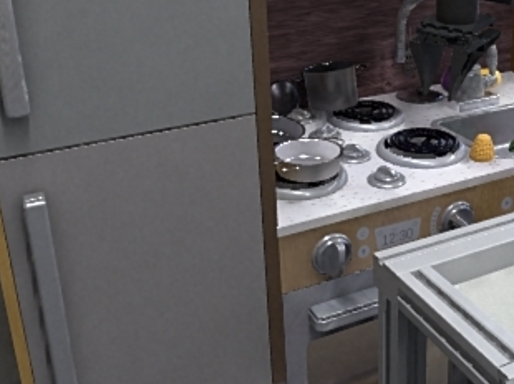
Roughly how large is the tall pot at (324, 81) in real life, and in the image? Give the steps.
Real size: about 8.3 cm
Edges: (306, 89), (356, 83)
Size in the image = sqrt((356 - 306)^2 + (89 - 83)^2) = 50 px
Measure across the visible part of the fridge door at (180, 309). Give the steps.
Real size: about 27.1 cm
Edges: (23, 319), (266, 304)
Size in the image = sqrt((266 - 23)^2 + (319 - 304)^2) = 243 px
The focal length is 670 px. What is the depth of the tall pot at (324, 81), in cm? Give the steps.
Depth = focal length * real size / size in the image = 670 * 8.3 / 50 = 111.2 cm
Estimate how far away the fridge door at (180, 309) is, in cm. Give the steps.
Depth = focal length * real size / size in the image = 670 * 27.1 / 243 = 74.7 cm
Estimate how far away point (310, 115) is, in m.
1.140
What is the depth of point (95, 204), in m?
0.687
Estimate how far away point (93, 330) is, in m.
0.724
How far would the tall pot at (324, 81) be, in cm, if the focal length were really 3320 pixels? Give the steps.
Depth = focal length * real size / size in the image = 3320 * 8.3 / 50 = 551.1 cm
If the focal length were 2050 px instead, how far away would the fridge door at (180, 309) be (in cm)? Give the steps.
Depth = focal length * real size / size in the image = 2050 * 27.1 / 243 = 228.6 cm
